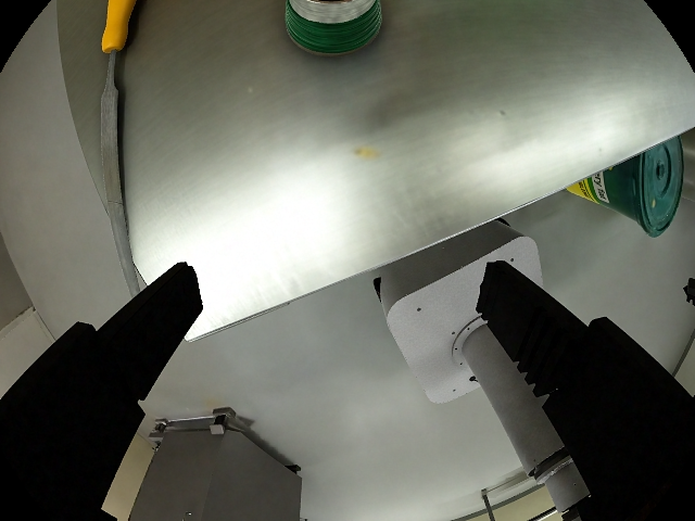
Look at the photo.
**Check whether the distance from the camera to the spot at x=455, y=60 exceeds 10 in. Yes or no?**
No.

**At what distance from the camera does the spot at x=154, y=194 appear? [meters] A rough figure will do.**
0.15 m.

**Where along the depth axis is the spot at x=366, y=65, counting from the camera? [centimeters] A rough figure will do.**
13 cm.

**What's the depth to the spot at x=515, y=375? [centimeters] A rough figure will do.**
59 cm.

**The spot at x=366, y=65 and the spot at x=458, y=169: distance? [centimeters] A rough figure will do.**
9 cm.

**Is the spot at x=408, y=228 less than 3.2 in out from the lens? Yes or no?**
No.

